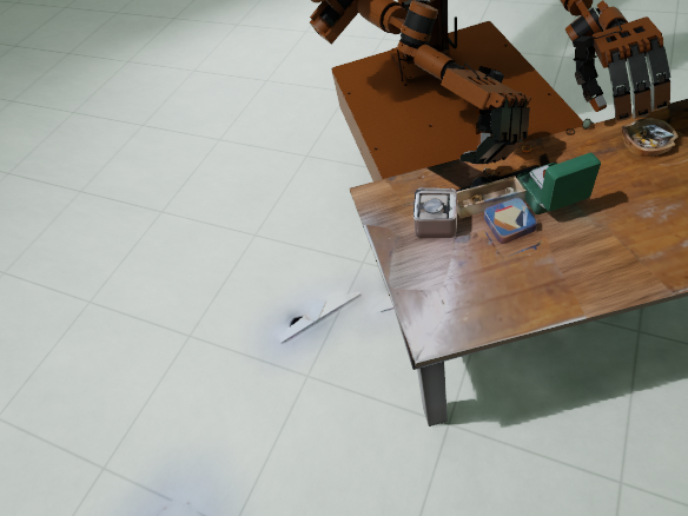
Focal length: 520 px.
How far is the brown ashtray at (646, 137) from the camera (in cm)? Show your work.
True span ≈ 10.9 cm
Edges: (626, 145), (672, 128)
Span in pixels = √((672 − 626)² + (145 − 128)²) = 49 px
Depth = focal length × true span / span in pixels = 520 × 10.9 / 49 = 115.7 cm
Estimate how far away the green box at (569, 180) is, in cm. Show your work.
True span ≈ 16.0 cm
Edges: (525, 195), (598, 171)
Span in pixels = √((598 − 525)² + (195 − 171)²) = 77 px
Depth = focal length × true span / span in pixels = 520 × 16.0 / 77 = 108.1 cm
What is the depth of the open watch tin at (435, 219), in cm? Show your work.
True span ≈ 10.8 cm
Edges: (435, 188), (435, 237)
Span in pixels = 237 − 188 = 49 px
Depth = focal length × true span / span in pixels = 520 × 10.8 / 49 = 114.6 cm
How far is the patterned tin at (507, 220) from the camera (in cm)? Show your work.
True span ≈ 9.5 cm
Edges: (490, 228), (531, 211)
Span in pixels = √((531 − 490)² + (228 − 211)²) = 44 px
Depth = focal length × true span / span in pixels = 520 × 9.5 / 44 = 112.3 cm
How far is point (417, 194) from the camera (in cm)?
112.3
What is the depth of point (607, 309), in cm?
96.8
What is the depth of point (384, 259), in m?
1.104
